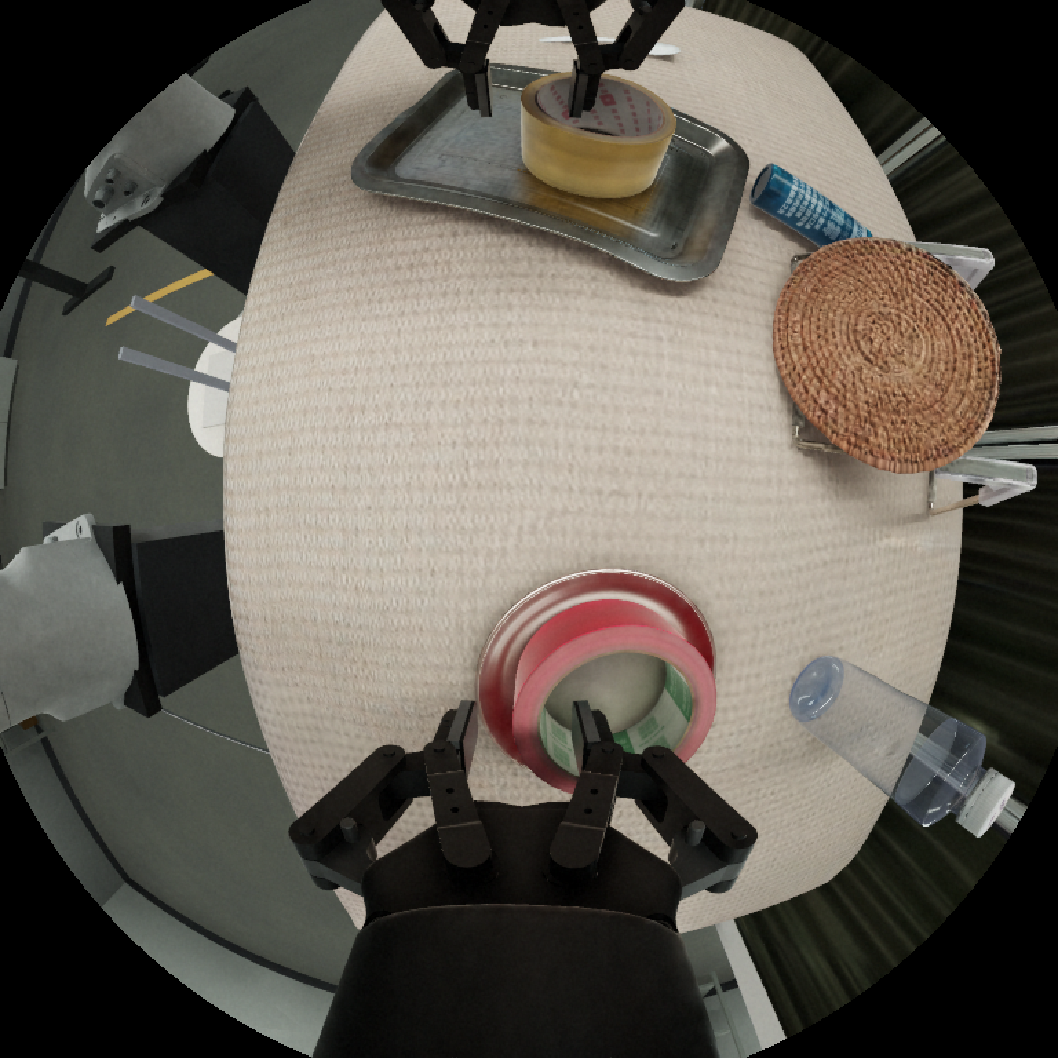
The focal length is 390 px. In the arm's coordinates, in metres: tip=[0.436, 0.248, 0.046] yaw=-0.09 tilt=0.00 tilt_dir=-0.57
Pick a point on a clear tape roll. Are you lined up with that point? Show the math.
Clear tape roll: pixel (634, 171)
Where the gripper would land: (524, 682)
Gap right in the picture ≈ 0.065 m
Gap up in the picture ≈ 0.302 m
Picture right, in the arm's axes = (cos(yaw), sin(yaw)) = (cos(-0.09), sin(-0.09)) = (0.996, -0.090)
Picture up, in the arm's axes = (-sin(yaw), cos(yaw)) = (0.090, 0.996)
Move = gap right * picture right + gap up * picture up = 0.065 * (0.996, -0.090) + 0.302 * (0.090, 0.996) = (0.092, 0.295) m
New position = tip + move = (0.436, 0.248) + (0.092, 0.295) = (0.528, 0.543) m
Distance to move = sqrt(0.092^2 + 0.295^2) = 0.309 m
Lined up (within 0.02 m)? 0.309 >= 0.02, so no
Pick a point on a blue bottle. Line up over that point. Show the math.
Blue bottle: pixel (827, 216)
Where the gripper would land: (524, 682)
Gap right in the picture ≈ 0.211 m
Gap up in the picture ≈ 0.308 m
Picture right, in the arm's axes = (cos(yaw), sin(yaw)) = (cos(-0.09), sin(-0.09)) = (0.996, -0.090)
Picture up, in the arm's axes = (-sin(yaw), cos(yaw)) = (0.090, 0.996)
Move = gap right * picture right + gap up * picture up = 0.211 * (0.996, -0.090) + 0.308 * (0.090, 0.996) = (0.238, 0.288) m
New position = tip + move = (0.436, 0.248) + (0.238, 0.288) = (0.674, 0.536) m
Distance to move = sqrt(0.238^2 + 0.288^2) = 0.374 m
Lined up before the move (within 0.02 m)? 0.374 >= 0.02, so no
